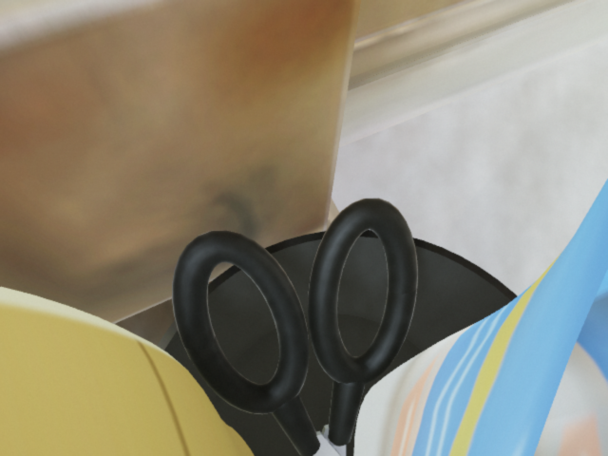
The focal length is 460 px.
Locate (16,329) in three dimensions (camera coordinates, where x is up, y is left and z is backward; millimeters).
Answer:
(-17, 47, -75)

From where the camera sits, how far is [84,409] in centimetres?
7.6

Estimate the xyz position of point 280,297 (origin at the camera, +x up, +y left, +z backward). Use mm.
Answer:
(-19, 6, -125)

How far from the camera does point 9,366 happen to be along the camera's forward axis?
0.070m

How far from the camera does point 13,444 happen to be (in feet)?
0.210

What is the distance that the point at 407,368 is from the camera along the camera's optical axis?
0.140 meters

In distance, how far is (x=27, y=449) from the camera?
0.214ft

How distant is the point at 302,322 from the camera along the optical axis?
0.428ft

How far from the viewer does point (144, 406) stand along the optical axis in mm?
88

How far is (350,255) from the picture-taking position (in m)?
0.154

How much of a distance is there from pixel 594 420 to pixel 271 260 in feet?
0.266

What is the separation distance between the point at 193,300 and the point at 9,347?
5.0 cm

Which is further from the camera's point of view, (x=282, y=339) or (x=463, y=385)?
(x=282, y=339)

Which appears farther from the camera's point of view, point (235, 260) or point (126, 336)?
point (235, 260)

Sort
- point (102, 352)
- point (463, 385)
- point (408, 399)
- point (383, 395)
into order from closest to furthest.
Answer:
point (463, 385), point (102, 352), point (408, 399), point (383, 395)

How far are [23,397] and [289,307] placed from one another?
69 millimetres

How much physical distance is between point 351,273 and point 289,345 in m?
0.049
